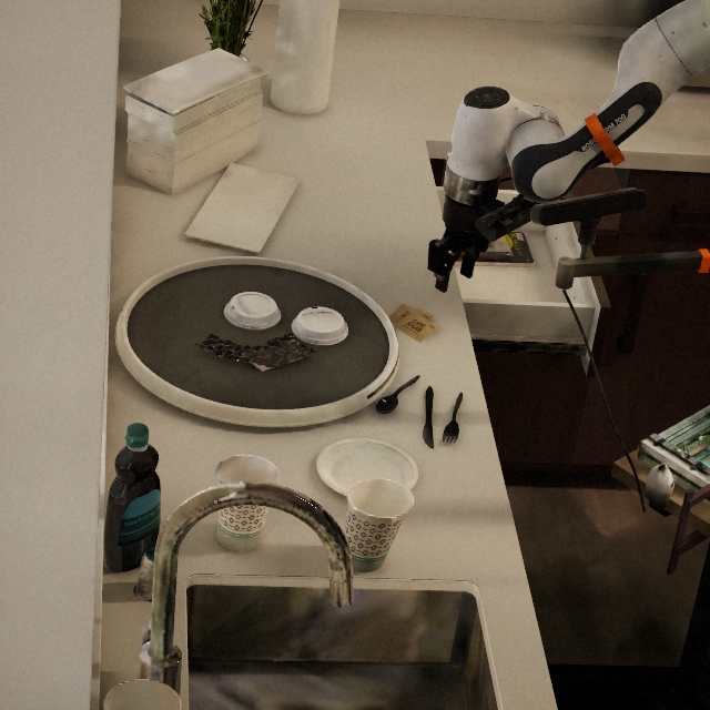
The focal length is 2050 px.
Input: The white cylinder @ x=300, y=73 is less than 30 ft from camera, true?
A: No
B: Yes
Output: B: Yes
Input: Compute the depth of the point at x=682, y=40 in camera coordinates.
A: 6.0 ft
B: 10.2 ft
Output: B: 10.2 ft
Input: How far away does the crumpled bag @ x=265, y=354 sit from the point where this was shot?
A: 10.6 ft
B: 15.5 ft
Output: A: 10.6 ft
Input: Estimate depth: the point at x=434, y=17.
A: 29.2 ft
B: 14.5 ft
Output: B: 14.5 ft
